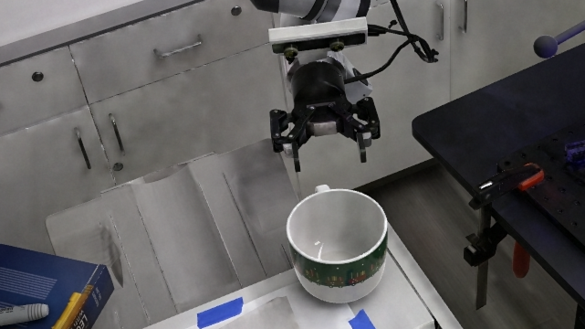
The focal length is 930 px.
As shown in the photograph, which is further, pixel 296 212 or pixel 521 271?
pixel 521 271

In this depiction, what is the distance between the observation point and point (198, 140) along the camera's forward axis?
7.261 feet

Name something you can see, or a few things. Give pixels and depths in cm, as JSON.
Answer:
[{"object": "marker", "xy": [16, 317], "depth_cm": 109.2}, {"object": "drawer", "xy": [161, 43], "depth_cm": 200.4}, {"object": "white green mug", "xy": [346, 241], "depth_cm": 118.3}]

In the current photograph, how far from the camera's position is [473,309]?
90.87 inches

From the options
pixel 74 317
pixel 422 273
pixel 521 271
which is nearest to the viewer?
pixel 74 317

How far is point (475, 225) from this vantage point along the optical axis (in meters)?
2.502

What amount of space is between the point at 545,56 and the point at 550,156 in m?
0.131

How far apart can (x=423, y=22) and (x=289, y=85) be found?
3.354 ft

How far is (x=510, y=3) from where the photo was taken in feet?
7.667

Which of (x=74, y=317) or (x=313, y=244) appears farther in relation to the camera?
(x=313, y=244)

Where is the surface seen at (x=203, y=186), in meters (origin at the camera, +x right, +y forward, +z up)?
(-0.125, 1.311, -0.031)

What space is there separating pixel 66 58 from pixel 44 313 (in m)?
0.945

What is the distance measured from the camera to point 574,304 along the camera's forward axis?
7.489ft

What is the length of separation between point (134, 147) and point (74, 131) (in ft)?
0.519

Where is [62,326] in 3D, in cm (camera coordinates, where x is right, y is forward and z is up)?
(-26.8, 109.2, -18.9)

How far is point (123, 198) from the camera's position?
1.296 m

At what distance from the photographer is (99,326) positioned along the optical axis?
1223 millimetres

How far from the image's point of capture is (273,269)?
4.168 ft
